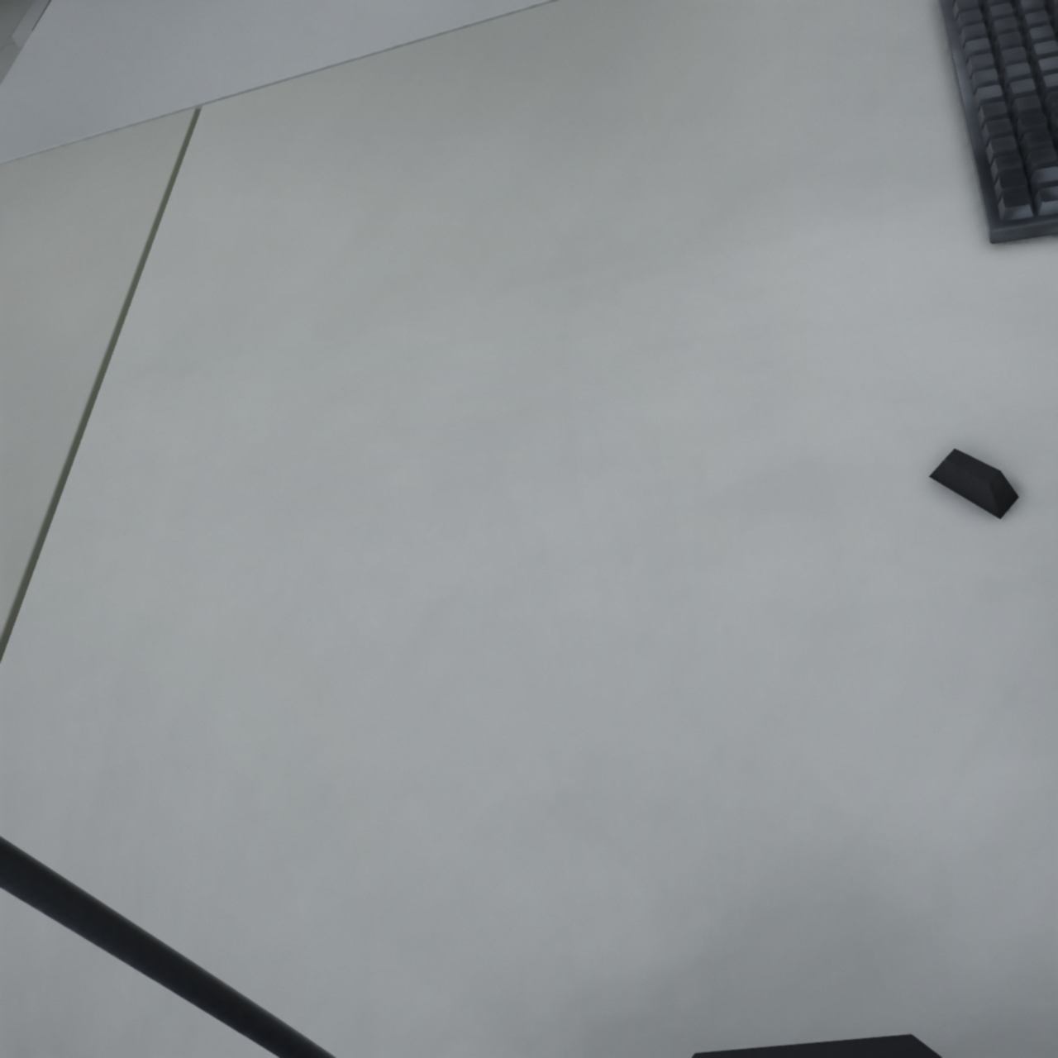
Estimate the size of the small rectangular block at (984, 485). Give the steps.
Physical size ≈ 3.7 cm
Edge pixels: (943, 460), (1014, 503)
Apparent size = √((1014 − 943)² + (503 − 460)²) = 83 px
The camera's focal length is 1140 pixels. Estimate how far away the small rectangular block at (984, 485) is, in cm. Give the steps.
Distance = focal length × physical size / apparent size = 1140 × 3.7 / 83 = 50.8 cm
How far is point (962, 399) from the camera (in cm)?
58.1
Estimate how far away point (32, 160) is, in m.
1.107
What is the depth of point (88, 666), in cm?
64.0
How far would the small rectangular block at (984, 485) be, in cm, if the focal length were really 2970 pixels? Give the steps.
Distance = focal length × physical size / apparent size = 2970 × 3.7 / 83 = 132.4 cm
